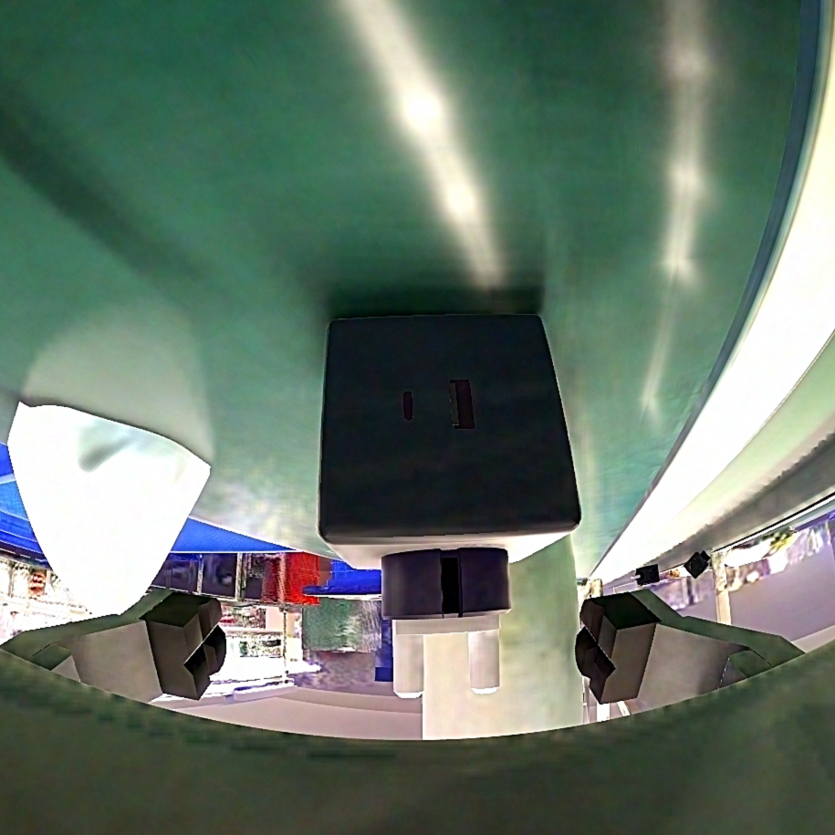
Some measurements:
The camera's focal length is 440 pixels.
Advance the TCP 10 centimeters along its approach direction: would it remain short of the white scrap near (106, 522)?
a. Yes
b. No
b
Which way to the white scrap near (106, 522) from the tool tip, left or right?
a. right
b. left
b
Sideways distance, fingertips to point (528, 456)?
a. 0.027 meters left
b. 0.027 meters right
b
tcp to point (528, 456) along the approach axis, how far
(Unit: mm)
9 millimeters
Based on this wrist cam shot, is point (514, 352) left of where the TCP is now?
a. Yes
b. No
b
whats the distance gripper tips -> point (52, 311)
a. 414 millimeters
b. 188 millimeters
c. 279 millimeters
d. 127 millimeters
d
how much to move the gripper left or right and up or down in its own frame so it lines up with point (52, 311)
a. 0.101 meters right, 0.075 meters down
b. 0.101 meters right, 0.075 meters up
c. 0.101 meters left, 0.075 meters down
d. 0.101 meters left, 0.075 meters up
d
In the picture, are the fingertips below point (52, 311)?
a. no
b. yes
b
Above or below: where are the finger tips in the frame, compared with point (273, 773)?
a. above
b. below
a
